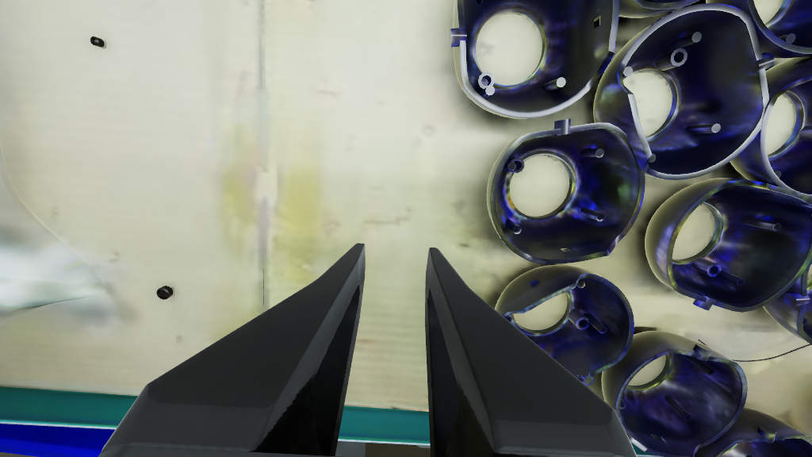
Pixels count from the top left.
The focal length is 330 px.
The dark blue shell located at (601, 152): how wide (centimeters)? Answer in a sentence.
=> To fit around the dark blue shell located at (601, 152), the fingers should spread 6.8 centimeters.
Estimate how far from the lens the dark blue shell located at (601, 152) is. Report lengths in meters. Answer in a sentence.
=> The z-distance from the camera to the dark blue shell located at (601, 152) is 0.150 meters.
